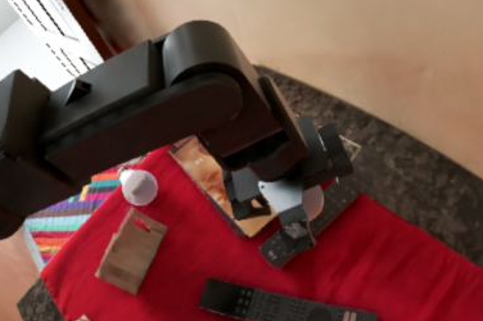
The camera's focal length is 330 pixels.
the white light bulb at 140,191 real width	6 centimetres
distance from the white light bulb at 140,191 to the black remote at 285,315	28 centimetres
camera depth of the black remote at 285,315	39 centimetres
